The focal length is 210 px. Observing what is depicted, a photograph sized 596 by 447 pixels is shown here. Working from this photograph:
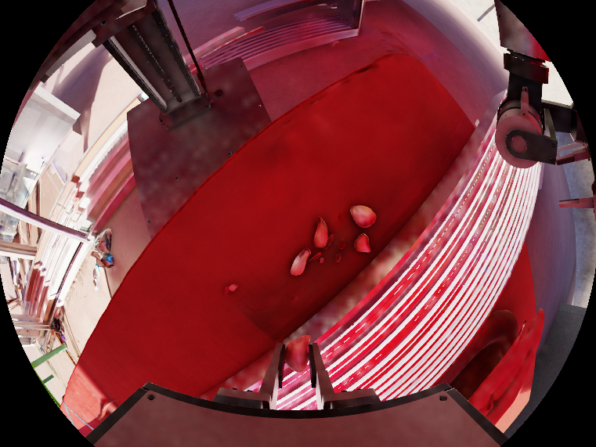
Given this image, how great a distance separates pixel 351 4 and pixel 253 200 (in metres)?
1.625

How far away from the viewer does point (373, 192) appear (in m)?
0.249

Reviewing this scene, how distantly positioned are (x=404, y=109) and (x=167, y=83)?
0.590 meters

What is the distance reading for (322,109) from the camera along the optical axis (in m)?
0.245

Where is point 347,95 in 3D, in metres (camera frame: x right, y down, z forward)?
(0.070, -0.181, 0.250)

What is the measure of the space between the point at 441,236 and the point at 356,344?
160 millimetres

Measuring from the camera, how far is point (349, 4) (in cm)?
81.4

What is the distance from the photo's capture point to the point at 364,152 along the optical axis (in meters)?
0.250

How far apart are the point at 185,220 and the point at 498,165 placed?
19.25 inches

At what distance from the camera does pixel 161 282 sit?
0.216 m

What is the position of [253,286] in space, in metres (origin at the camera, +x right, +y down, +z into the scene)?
(-0.052, 0.074, 0.230)

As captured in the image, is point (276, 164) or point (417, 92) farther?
point (417, 92)

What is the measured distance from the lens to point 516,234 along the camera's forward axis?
242 millimetres

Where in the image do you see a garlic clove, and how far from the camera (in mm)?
(292, 355), 141 mm

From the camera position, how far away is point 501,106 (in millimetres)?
134

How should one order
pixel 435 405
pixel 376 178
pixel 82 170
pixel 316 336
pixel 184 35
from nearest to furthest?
pixel 435 405
pixel 316 336
pixel 376 178
pixel 184 35
pixel 82 170

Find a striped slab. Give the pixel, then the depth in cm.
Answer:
[390,337], 20.6 cm

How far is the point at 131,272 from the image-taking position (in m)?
0.211

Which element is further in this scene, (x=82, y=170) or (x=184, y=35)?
(x=82, y=170)
